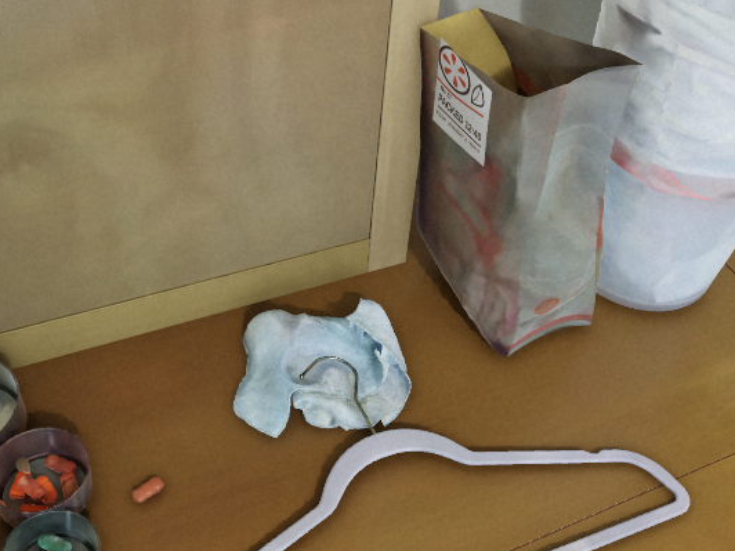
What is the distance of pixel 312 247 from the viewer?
82.3 centimetres

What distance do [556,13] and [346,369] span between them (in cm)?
43.0

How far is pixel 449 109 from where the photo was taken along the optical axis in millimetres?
719

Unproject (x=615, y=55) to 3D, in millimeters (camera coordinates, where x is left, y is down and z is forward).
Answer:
(-181, -161, 657)

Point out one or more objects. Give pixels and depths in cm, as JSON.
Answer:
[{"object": "paper bag", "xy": [478, 202], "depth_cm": 73.5}, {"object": "light blue cloth", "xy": [275, 348], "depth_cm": 76.7}, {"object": "hanger", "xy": [402, 438], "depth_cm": 72.8}]

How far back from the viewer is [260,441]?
0.732 meters

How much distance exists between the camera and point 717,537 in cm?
71.1

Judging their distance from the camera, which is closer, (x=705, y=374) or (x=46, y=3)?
(x=46, y=3)

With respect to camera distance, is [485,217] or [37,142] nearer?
[37,142]

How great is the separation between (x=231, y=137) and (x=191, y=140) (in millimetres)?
32

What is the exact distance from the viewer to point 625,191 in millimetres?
783

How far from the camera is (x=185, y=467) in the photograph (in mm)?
709

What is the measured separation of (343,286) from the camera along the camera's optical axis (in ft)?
2.822

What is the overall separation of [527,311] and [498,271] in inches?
1.96

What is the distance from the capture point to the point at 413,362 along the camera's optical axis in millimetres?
804

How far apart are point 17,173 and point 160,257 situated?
0.145 metres

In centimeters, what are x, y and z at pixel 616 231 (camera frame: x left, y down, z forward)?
(-22.6, -4.0, 81.7)
